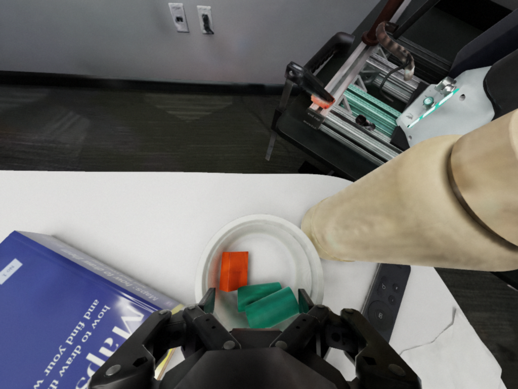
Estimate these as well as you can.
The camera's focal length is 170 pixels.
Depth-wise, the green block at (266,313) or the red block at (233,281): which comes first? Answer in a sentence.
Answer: Of the green block at (266,313) and the red block at (233,281), the shallower in depth is the green block.
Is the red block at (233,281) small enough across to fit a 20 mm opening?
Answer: No.
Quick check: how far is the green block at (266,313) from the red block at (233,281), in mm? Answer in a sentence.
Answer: The distance separating the green block at (266,313) and the red block at (233,281) is roughly 57 mm.
